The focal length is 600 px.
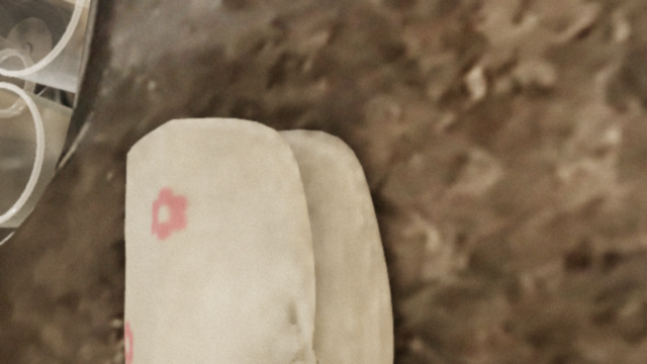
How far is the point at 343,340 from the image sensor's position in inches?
7.38

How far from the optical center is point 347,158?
19.7 centimetres

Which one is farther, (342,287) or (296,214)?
(342,287)

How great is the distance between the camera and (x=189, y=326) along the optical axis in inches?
6.93

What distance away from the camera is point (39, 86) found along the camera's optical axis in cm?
48.2

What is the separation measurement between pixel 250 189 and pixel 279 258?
2.2 centimetres

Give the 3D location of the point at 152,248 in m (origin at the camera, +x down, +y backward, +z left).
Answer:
(0.021, -0.192, 0.055)

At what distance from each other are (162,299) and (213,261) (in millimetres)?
21

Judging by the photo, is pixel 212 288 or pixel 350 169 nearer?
pixel 212 288

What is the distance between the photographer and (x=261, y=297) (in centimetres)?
16.9

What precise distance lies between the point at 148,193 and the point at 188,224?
2.8cm

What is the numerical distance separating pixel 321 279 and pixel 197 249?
0.134ft

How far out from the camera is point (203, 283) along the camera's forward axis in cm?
17.6

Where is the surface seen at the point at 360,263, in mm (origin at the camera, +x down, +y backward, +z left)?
(26, -190, -12)

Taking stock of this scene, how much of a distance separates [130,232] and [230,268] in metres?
0.062

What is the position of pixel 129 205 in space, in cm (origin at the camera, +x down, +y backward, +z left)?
(0.9, -22.1, 7.1)

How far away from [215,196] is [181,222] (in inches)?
0.57

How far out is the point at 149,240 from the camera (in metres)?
0.196

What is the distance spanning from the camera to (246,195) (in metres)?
0.174

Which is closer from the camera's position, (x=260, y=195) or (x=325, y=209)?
(x=260, y=195)

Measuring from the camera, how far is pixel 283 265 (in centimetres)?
16.6
